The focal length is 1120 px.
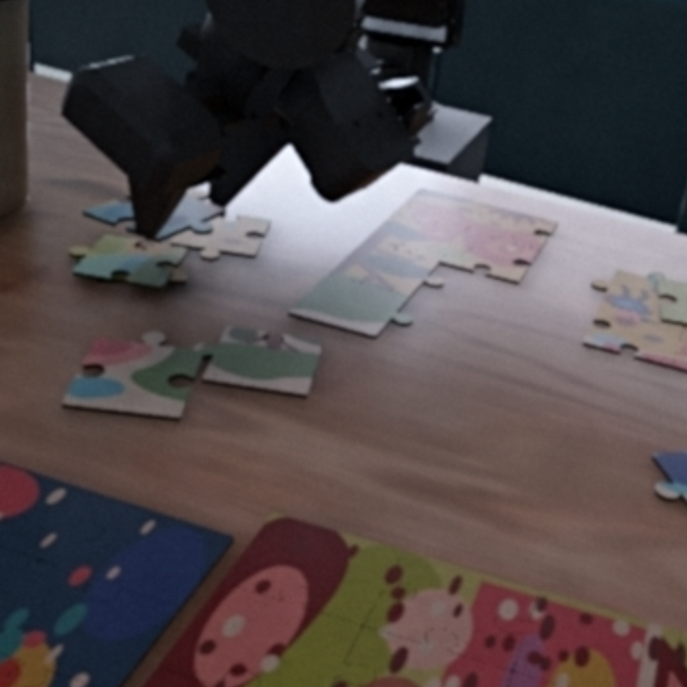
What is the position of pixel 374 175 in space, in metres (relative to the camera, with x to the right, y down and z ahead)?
(0.015, -0.076, 0.522)

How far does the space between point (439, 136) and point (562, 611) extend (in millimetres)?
586

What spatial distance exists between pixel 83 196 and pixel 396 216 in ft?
0.66

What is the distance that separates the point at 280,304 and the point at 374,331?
0.06 meters

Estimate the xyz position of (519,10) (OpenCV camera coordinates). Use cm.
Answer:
(17.5, -32.5, 113.2)

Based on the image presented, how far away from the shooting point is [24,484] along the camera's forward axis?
0.46 meters

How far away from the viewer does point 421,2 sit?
86.1 centimetres

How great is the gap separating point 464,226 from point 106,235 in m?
0.24

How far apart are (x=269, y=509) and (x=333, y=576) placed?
52mm

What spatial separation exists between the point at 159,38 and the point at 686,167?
1.926 feet

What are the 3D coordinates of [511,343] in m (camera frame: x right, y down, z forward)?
(0.094, 0.000, 0.624)

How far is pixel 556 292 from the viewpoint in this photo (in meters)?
0.69

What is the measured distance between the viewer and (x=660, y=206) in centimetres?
114.5

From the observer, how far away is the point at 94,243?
679 mm

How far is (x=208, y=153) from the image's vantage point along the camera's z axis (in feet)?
1.66

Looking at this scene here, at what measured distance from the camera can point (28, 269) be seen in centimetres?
64.0

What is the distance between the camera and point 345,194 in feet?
1.75

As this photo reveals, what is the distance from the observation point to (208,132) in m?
0.51
